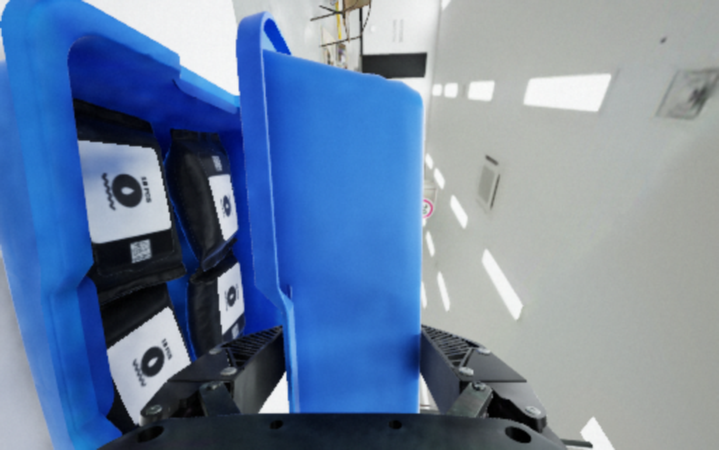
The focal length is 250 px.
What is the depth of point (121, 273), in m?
0.177
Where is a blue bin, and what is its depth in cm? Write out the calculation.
Position in the image: (336, 198)
Opposite edges: (248, 212), (422, 212)
Size in pixels = 422 - 248 = 174 px
Physical size ≈ 8.1 cm
Depth = focal length * physical size / size in pixels = 250 * 8.1 / 174 = 11.6 cm
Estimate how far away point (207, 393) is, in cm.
8.0
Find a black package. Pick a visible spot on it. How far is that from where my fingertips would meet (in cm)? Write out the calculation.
Where the fingertips would meet: at (353, 337), depth ≈ 17.0 cm
Black package: at (194, 161), depth ≈ 22.8 cm
Forward = object depth - fingertip depth = 22.8 - 17.0 = 5.8 cm
Right of the fingertips ≈ -14.5 cm
Down from the fingertips ≈ -13.3 cm
Total distance = sqrt(forward^2 + right^2 + down^2) = sqrt(5.8^2 + (-14.5)^2 + (-13.3)^2) = 20.5 cm
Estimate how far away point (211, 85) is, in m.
0.203
